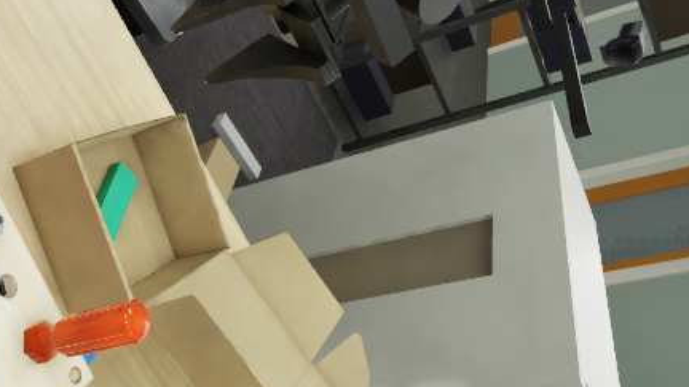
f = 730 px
Does the red toy screwdriver at (82, 327) fall at a range of less than 200 millimetres from the camera? True or false?
false
quick q: the cardboard box at (246, 324) under 1000 millimetres from the cam? True or false?
true
Depth to the surface at (490, 271), please. [mm] Number only.
1565
I need to know: is the surface at (262, 375) over 380 millimetres from the camera? True or false?
true
